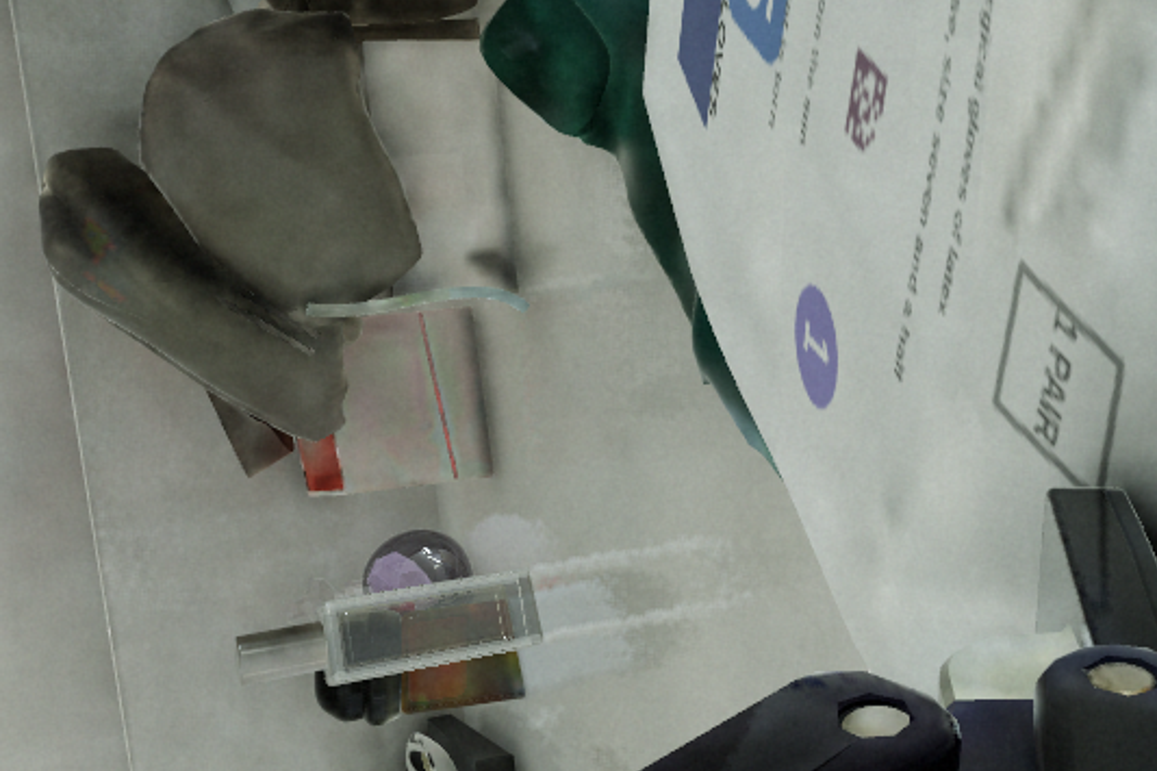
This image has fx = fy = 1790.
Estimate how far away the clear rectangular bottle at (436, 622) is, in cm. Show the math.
Real span ≈ 8.4 cm
Opposite edges: (325, 644), (535, 604)
Apparent span = √((535 − 325)² + (644 − 604)²) = 214 px
Distance from the camera = focal length × real span ÷ apparent span = 1790 × 8.4 ÷ 214 = 70.3 cm
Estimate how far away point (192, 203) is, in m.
0.595
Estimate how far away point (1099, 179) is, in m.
0.157
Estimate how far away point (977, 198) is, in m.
0.177
